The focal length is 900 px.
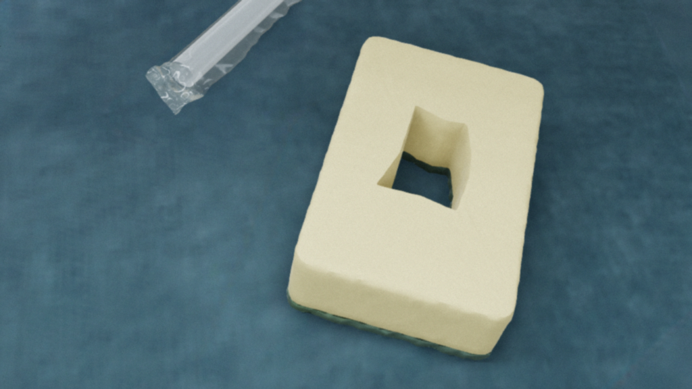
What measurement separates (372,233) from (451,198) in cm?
5.8

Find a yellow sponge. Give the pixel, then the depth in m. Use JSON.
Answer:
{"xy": [454, 104], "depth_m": 0.323}

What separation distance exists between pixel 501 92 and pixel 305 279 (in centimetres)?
10.8

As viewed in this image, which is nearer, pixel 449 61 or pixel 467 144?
pixel 467 144

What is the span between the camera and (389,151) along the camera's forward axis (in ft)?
1.00

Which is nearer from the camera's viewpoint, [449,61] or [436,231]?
[436,231]

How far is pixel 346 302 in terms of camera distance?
283 millimetres

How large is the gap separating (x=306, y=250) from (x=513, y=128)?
0.09 m

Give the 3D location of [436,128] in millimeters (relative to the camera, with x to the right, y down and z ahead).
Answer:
(33, -24, 321)

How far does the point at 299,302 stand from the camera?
0.953 feet

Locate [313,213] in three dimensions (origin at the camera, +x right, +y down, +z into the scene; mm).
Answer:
(-10, 6, 284)

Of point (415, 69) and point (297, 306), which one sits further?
point (415, 69)

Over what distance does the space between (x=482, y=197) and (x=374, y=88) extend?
0.06 m

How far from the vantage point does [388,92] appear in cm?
32.2

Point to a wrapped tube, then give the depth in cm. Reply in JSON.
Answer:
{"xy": [186, 86], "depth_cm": 33.6}

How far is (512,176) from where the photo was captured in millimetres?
306

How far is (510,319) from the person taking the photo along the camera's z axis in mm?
276

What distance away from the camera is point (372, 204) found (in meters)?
0.29

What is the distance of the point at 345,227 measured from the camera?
283 mm
